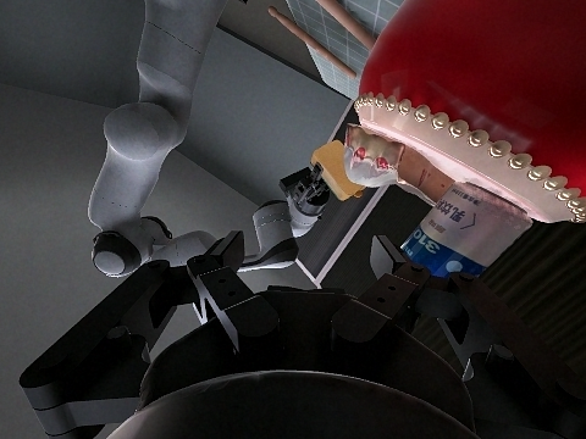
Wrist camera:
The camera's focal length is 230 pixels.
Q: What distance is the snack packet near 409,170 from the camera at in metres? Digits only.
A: 0.200
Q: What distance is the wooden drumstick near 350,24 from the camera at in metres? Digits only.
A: 0.329
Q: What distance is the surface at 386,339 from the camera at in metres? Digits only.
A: 0.066
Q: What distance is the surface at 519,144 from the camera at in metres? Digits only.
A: 0.122
